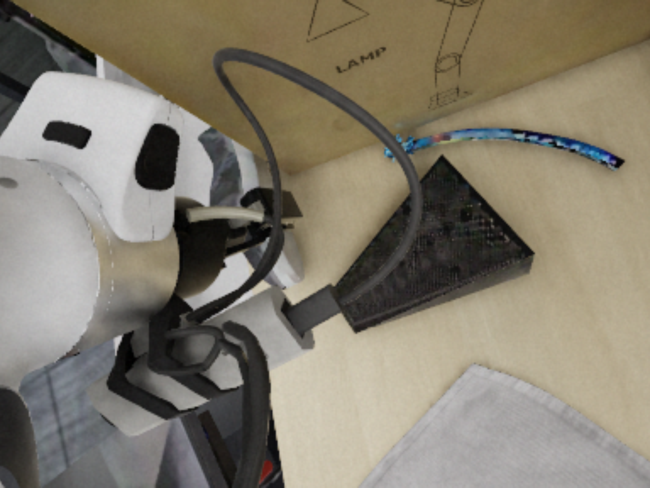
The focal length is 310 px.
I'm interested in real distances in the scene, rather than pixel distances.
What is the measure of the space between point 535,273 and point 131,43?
373 millimetres

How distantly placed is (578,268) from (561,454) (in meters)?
0.17

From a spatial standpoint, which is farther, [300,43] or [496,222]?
[496,222]

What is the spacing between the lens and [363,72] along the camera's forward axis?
0.25 meters

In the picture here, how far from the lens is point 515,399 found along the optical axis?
0.936 ft

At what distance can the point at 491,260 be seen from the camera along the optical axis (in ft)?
0.91

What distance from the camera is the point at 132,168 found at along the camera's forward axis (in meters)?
0.14

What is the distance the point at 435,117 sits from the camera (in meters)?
0.35

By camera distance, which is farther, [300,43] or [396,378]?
[396,378]

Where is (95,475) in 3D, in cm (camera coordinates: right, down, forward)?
(-40.7, 41.8, 61.0)

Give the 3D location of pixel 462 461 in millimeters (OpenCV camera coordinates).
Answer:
(137, 214, 293)

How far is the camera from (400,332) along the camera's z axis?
13.26 inches

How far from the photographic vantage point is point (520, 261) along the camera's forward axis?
26.8 cm

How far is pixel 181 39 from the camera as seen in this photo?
0.20 metres

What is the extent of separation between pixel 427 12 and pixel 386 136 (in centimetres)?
14.4

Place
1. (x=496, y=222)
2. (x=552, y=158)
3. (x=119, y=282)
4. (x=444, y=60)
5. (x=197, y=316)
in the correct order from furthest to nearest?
(x=552, y=158)
(x=496, y=222)
(x=444, y=60)
(x=197, y=316)
(x=119, y=282)

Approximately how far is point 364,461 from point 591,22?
46.6 centimetres
